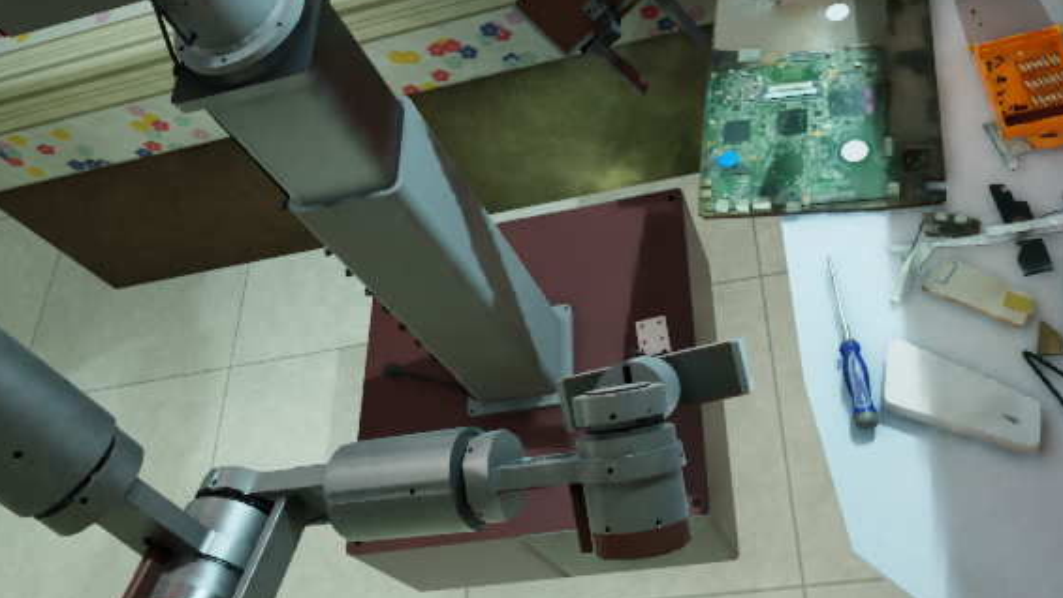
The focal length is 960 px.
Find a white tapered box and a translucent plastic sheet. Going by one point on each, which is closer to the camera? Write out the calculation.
White tapered box: at (1007, 424), depth ≈ 86.4 cm
Translucent plastic sheet: at (1022, 8), depth ≈ 110.5 cm
Compare the depths: 86.4 < 110.5
Answer: white tapered box
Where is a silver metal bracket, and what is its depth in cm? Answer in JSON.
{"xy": [1031, 228], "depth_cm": 96.3}
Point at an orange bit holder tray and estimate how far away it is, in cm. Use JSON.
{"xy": [1056, 113], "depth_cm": 101.4}
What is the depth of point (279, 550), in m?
0.70
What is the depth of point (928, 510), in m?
0.87
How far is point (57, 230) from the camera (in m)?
2.17
